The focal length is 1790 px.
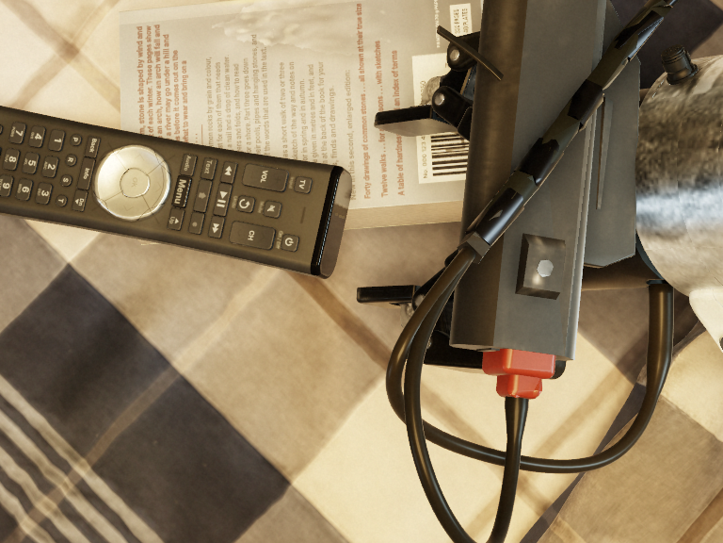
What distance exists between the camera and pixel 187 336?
2.789 feet

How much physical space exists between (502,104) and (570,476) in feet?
0.92

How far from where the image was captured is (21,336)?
85.7cm

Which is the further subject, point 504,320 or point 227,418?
point 227,418

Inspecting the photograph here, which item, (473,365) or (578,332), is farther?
(578,332)

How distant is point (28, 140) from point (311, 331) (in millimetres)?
158

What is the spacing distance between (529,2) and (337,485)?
0.31m

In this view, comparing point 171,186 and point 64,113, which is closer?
point 171,186

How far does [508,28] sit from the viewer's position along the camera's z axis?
0.59 m

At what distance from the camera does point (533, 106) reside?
591 millimetres

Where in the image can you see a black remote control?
(139, 193)

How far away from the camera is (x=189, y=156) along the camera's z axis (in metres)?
0.81

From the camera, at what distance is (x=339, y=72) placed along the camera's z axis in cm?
82.8

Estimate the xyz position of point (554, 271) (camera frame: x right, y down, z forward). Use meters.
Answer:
(0.063, 0.000, 0.586)

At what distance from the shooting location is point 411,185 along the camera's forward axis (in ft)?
2.67

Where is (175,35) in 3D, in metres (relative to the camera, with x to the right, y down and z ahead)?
(-0.088, -0.111, 0.845)

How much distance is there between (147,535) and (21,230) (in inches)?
6.34

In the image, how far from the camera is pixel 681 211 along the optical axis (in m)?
0.60
